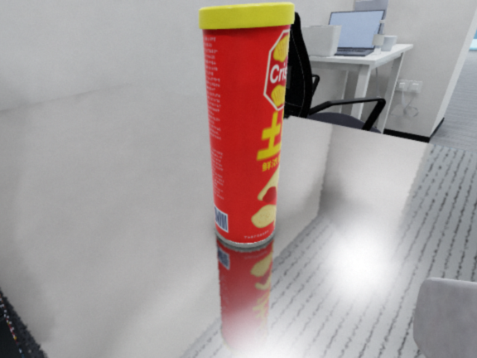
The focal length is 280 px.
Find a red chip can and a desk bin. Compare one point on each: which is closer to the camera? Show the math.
Red chip can: pixel (256, 116), depth ≈ 21.5 cm
Desk bin: pixel (320, 45), depth ≈ 174.9 cm
Depths: 21.5 < 174.9
Closer: red chip can
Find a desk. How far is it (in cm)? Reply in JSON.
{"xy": [371, 63], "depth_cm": 157.9}
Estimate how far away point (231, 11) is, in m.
0.179
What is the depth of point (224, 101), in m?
0.214
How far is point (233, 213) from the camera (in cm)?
26.7
